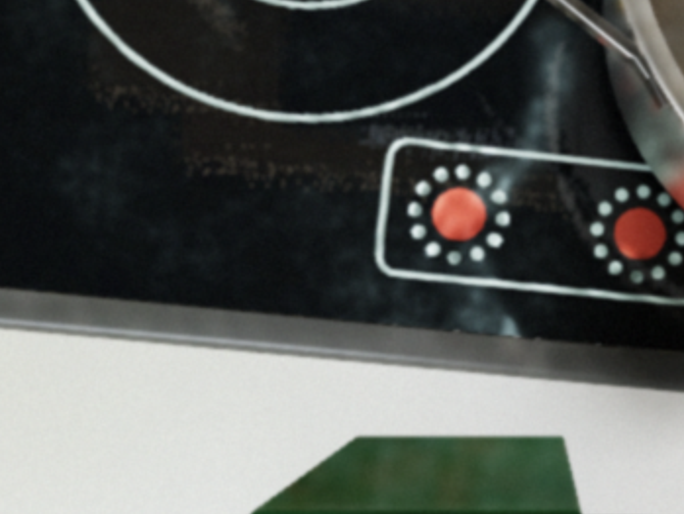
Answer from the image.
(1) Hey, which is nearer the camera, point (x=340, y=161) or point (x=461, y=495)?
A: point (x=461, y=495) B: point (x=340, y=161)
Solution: A
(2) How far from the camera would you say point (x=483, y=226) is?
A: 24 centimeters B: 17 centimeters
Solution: B
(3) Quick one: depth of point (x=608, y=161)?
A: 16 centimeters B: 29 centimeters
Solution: A
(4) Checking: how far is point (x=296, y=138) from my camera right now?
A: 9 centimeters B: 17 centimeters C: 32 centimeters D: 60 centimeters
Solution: B
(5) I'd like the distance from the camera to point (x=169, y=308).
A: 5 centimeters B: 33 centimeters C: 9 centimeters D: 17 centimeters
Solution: D
